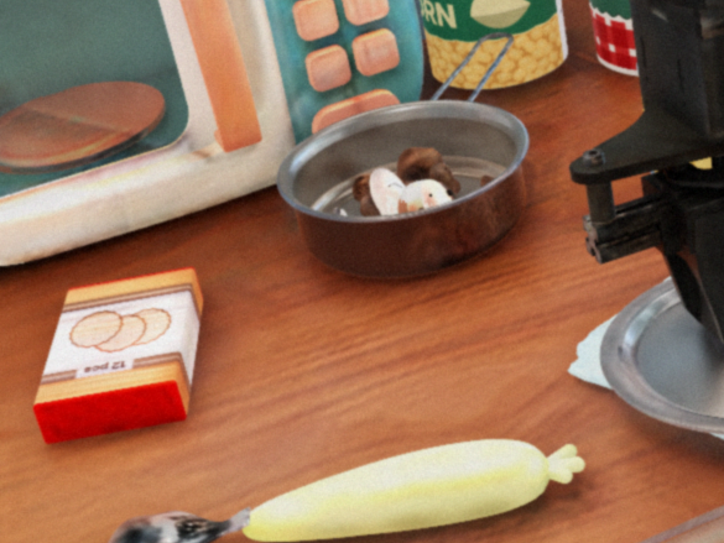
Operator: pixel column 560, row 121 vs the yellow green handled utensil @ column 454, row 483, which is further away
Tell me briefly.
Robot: The more distant is pixel column 560, row 121.
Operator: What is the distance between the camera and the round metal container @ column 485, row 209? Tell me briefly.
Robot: Approximately 21.2 inches.
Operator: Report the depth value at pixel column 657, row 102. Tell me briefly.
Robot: Looks like 16.6 inches.
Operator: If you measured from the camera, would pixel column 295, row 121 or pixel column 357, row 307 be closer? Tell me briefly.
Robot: It's pixel column 357, row 307.
